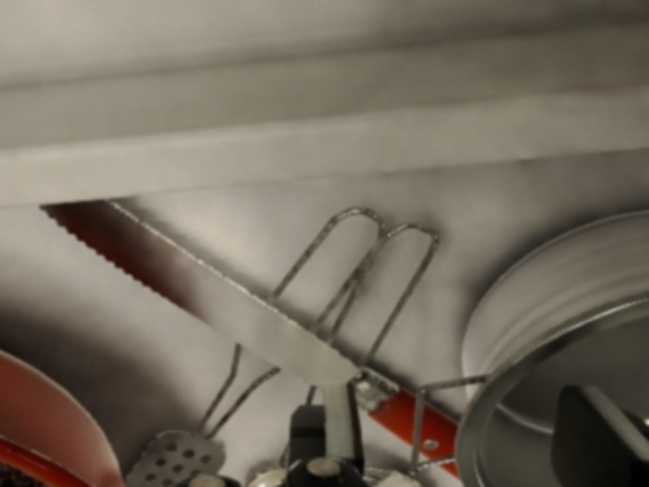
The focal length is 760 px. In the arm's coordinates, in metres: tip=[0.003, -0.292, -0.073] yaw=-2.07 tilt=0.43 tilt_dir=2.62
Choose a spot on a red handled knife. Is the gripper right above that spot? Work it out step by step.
Red handled knife: at (232, 320)
Going straight down, the gripper lands at: (446, 388)
Offset right in the image: about -0.053 m
Offset up in the image: about -0.009 m, after correcting for the viewing angle (in raw pixels, the point is above the landing spot)
Image right, in the arm's axes = (cos(yaw), sin(yaw)) = (cos(-2.07), sin(-2.07)) = (-0.479, -0.878)
Image up, in the arm's axes = (-sin(yaw), cos(yaw)) = (0.878, -0.479)
Move = offset right * image right + offset up * image up = -0.053 * (-0.479, -0.878) + (-0.009) * (0.878, -0.479) = (0.017, 0.051) m
Target = tip + move = (0.003, -0.292) + (0.017, 0.051) = (0.020, -0.241) m
Distance to move = sqrt(0.017^2 + 0.051^2) = 0.054 m
Lined up (within 0.02 m)? 0.054 >= 0.02, so no
